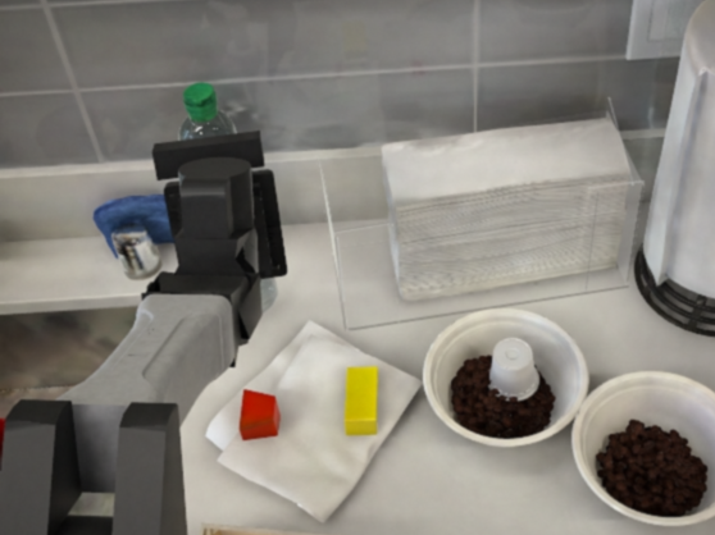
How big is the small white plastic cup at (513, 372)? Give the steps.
Actual size ≈ 5.6 cm
Opposite edges: (513, 337), (513, 396)
Apparent size = 396 - 337 = 59 px
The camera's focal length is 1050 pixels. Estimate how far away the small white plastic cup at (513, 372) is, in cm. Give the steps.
Depth = focal length · actual size / apparent size = 1050 · 5.6 / 59 = 99.7 cm
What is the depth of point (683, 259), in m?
1.035
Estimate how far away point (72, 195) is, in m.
1.148
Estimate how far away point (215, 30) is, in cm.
100.9
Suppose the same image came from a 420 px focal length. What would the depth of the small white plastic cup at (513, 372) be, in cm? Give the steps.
Depth = focal length · actual size / apparent size = 420 · 5.6 / 59 = 39.9 cm
